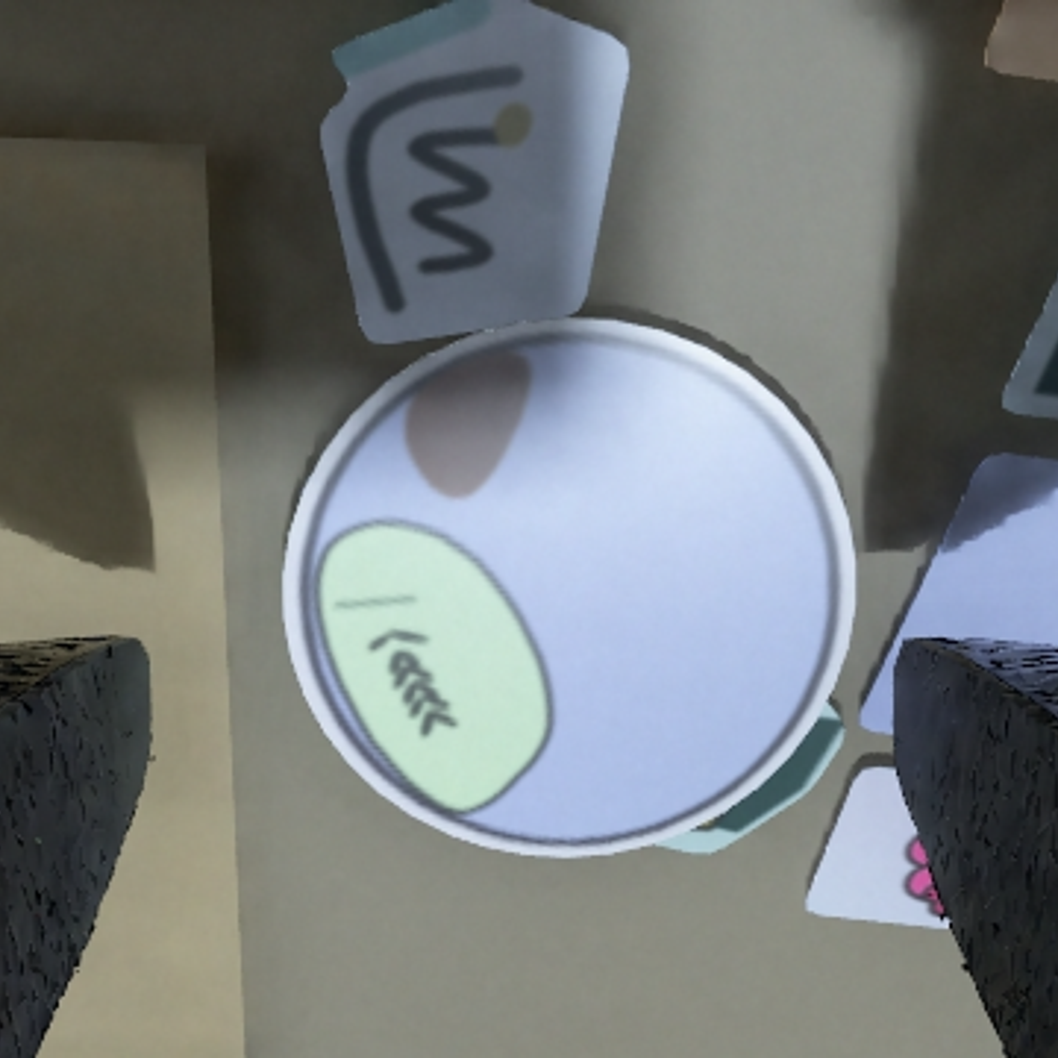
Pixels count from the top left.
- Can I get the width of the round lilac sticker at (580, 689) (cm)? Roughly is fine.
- 5cm
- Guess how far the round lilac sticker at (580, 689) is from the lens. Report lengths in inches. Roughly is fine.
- 8in
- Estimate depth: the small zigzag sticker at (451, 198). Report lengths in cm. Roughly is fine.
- 18cm
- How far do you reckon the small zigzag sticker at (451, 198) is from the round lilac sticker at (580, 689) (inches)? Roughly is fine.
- 2in
